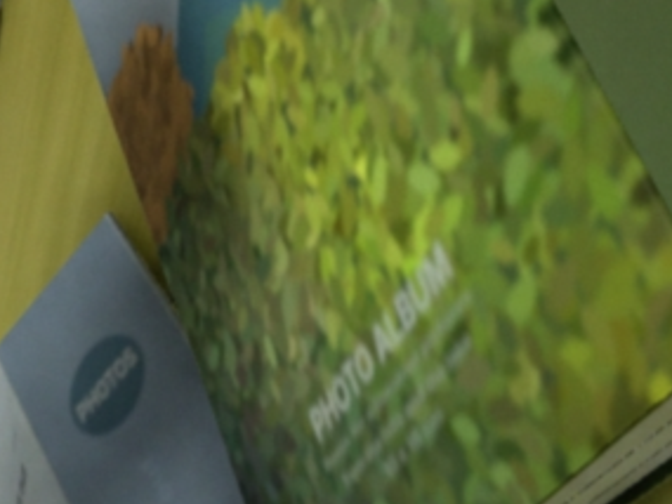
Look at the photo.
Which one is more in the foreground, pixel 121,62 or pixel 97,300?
Pixel 121,62
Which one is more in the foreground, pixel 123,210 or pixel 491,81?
Pixel 491,81
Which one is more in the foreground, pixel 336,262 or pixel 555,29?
Pixel 555,29
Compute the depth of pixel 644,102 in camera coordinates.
Roughly 14.4 centimetres
